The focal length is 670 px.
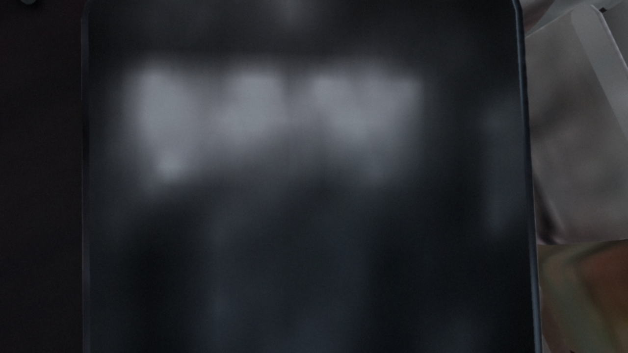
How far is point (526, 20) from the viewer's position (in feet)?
0.502

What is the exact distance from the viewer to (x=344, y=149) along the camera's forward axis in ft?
0.276

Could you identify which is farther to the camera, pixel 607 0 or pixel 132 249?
pixel 607 0

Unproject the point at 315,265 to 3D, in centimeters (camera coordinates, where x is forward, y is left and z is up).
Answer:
(8.3, 0.0, -1.1)

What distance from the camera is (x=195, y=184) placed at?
8.4cm

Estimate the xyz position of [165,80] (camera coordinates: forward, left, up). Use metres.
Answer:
(0.085, 0.019, 0.012)

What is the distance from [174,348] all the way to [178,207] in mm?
17

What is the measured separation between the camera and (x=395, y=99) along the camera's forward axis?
85 mm

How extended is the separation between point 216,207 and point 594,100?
7.9cm

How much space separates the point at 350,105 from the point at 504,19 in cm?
2.3

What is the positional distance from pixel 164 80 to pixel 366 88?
0.085 feet

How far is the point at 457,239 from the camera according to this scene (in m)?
0.083

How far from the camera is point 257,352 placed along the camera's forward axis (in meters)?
0.082

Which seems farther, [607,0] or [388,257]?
[607,0]

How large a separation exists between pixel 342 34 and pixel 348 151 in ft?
0.050

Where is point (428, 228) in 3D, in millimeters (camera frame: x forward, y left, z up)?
(83, -14, -6)

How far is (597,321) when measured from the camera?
0.493ft

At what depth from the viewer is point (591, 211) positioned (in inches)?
5.26

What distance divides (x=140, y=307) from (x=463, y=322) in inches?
1.58

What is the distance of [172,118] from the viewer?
3.34 inches
